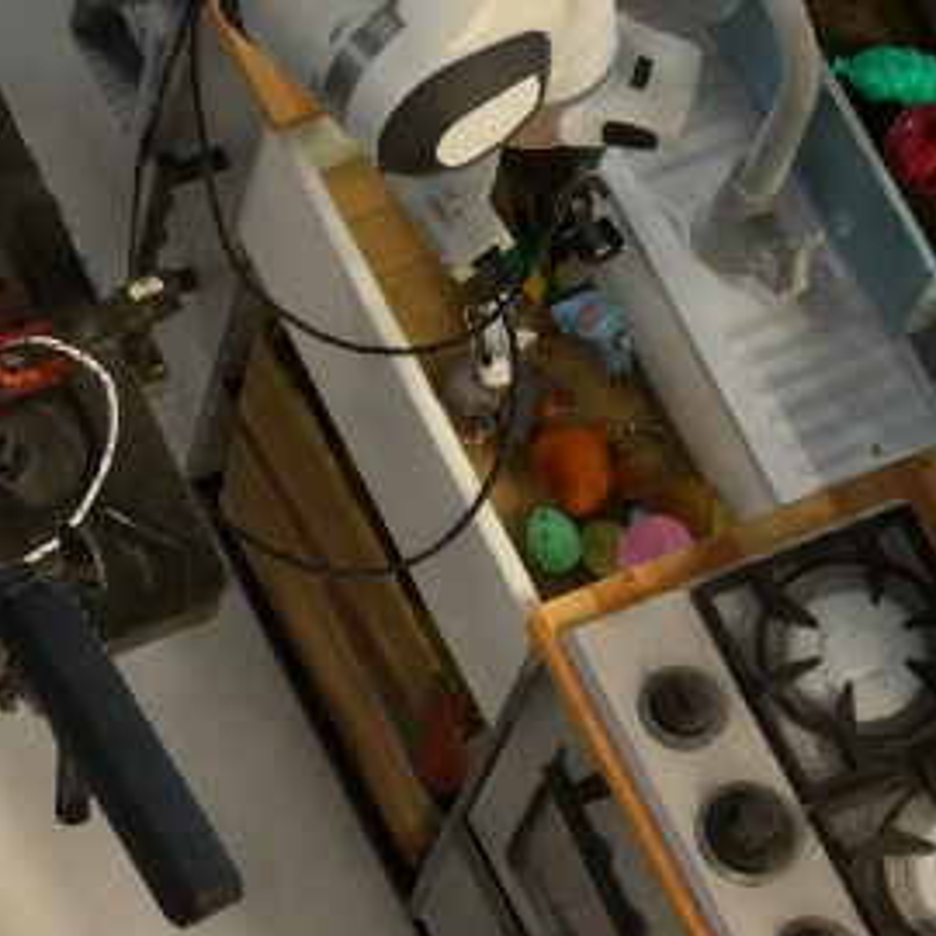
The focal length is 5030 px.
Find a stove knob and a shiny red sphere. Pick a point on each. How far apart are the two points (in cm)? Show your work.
Stove knob: at (743, 833), depth ~ 271.7 cm
Shiny red sphere: at (913, 140), depth ~ 274.8 cm
Gap across the image ~ 39.0 cm
Depth gap = 274.8 - 271.7 = 3.1 cm
Distance = sqrt(gap across the image**2 + depth gap**2) = sqrt(39.0**2 + 3.1**2) = 39.1 cm
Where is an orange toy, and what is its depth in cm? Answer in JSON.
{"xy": [580, 469], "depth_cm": 286.8}
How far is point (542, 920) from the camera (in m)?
3.04
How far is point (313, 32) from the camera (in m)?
2.69
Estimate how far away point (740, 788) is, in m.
2.75
